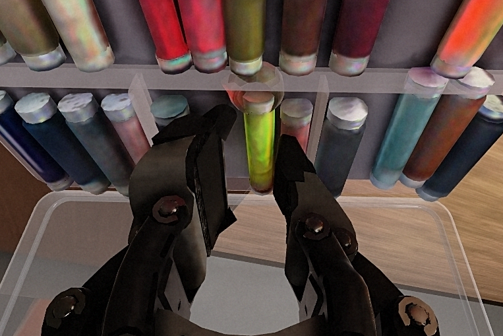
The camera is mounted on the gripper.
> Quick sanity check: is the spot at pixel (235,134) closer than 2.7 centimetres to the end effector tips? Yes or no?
yes
